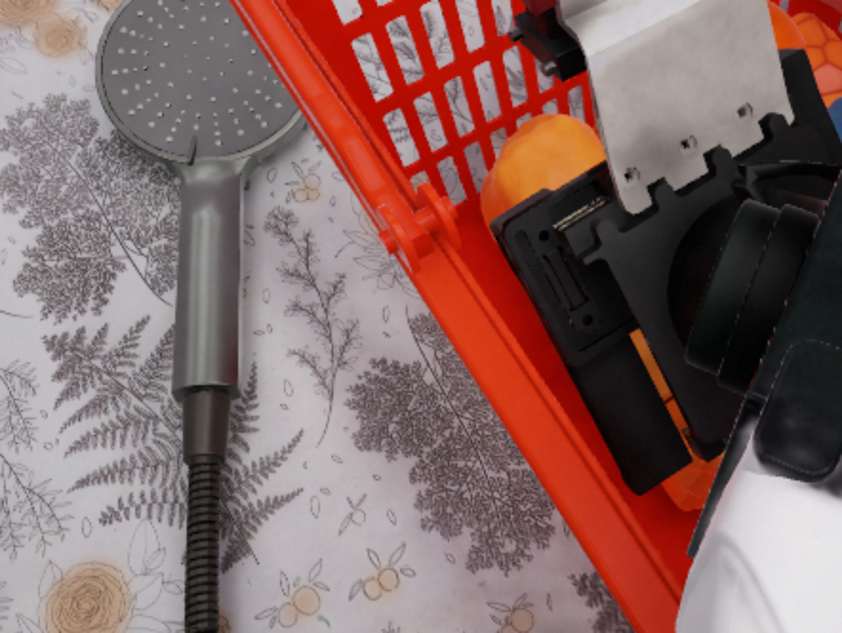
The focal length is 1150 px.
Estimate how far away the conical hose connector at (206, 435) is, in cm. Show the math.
Actual size ≈ 3.2 cm
Edge pixels: (206, 392), (206, 463)
Size in pixels = 463 − 392 = 71 px
Depth = focal length × actual size ÷ size in pixels = 1150 × 3.2 ÷ 71 = 51.8 cm
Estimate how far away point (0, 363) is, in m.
0.573
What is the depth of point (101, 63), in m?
0.616
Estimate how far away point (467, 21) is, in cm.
65.9
